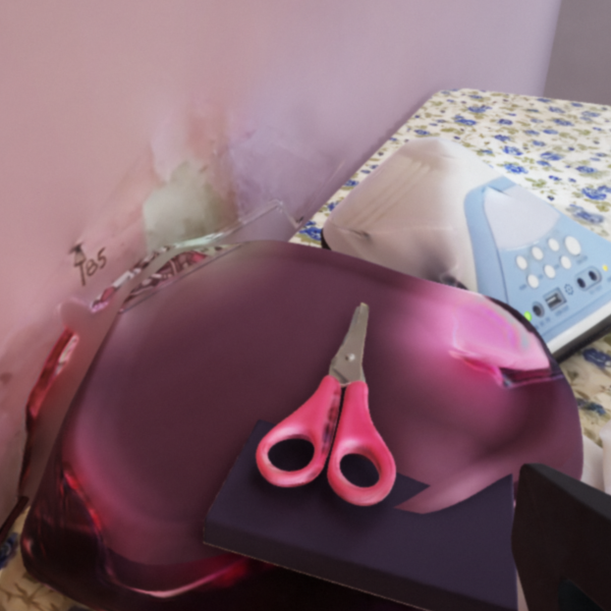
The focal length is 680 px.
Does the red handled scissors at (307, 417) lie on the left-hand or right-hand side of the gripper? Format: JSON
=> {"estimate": "right"}
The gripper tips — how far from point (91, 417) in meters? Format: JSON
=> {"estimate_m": 0.230}
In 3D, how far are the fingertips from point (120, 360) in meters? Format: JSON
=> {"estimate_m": 0.256}
